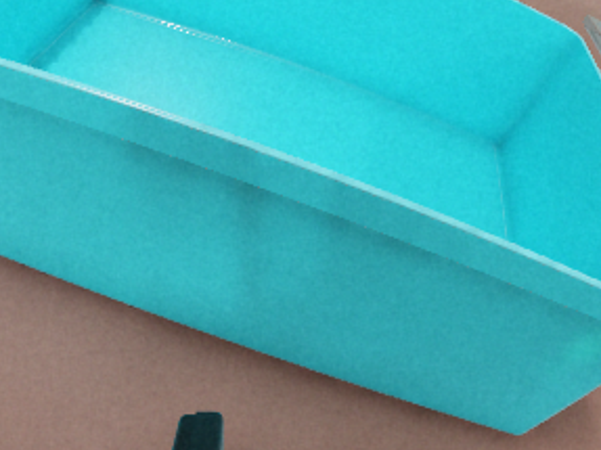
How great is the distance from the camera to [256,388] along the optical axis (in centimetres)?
23.5

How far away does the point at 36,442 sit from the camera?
0.189m

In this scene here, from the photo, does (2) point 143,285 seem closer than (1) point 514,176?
Yes

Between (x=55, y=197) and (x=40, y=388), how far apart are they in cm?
7.0

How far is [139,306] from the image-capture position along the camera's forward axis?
238 millimetres

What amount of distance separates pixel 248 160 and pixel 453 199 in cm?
21.8

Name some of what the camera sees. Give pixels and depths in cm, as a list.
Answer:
- cyan plastic bin (181, 174): 18.1 cm

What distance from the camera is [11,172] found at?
0.637ft

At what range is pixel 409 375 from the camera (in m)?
0.235

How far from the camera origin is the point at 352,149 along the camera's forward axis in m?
0.361

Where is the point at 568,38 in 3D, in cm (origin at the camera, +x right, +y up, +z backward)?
(17.4, 12.1, -36.2)

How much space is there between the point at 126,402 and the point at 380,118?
0.837 ft

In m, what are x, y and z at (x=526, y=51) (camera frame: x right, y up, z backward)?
(0.149, 0.114, -0.375)

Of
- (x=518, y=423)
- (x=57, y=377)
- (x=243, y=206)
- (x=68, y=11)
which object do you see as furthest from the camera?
(x=68, y=11)

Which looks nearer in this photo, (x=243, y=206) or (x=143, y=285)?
(x=243, y=206)

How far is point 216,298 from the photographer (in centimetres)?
22.3

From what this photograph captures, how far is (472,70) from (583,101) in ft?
0.282

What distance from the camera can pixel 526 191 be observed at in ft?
1.162
